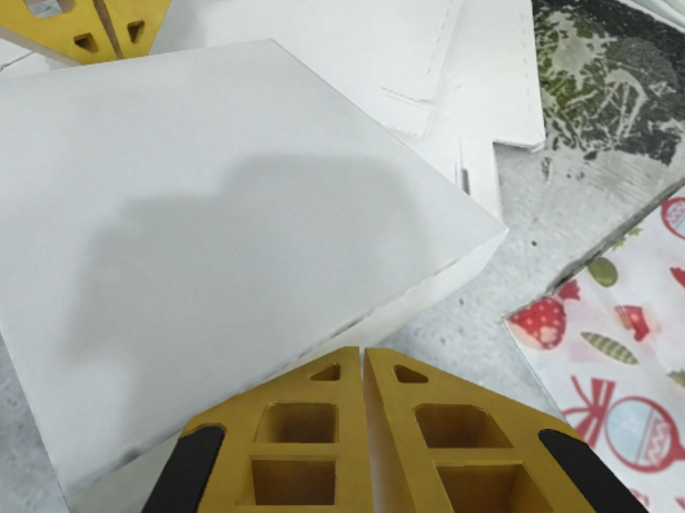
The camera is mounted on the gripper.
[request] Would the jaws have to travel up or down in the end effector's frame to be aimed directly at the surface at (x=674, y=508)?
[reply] down
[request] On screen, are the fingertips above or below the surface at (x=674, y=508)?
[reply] above
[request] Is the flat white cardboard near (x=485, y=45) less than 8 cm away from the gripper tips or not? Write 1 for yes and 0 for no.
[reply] 0
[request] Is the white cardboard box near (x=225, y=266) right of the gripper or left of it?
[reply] left
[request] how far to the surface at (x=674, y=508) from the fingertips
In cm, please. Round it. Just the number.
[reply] 14
